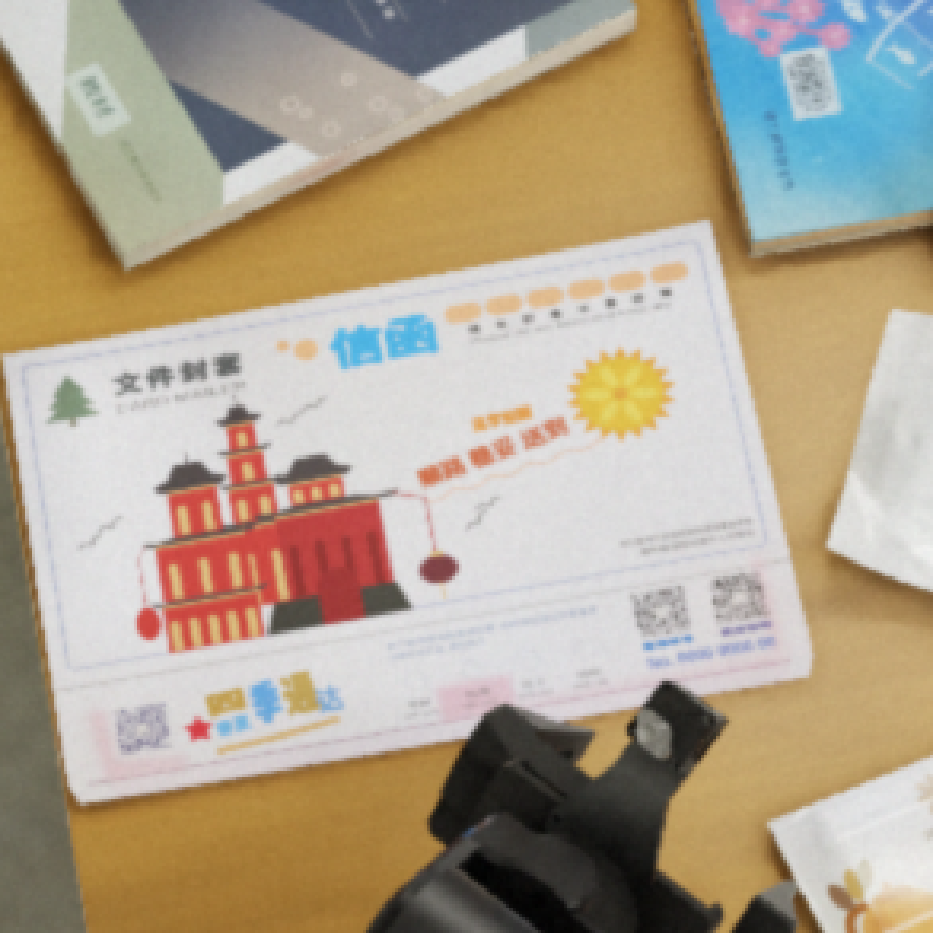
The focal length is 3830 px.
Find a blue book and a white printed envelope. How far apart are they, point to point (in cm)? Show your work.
Blue book: at (829, 160), depth ≈ 171.3 cm
White printed envelope: at (208, 495), depth ≈ 171.5 cm
Gap across the image ≈ 31.5 cm
Depth gap = 171.5 − 171.3 = 0.2 cm
Straight-line distance = √(gap across the image² + depth gap²) = √(31.5² + 0.2²) = 31.5 cm
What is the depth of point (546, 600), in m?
1.666
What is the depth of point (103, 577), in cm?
170.8
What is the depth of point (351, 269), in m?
1.751
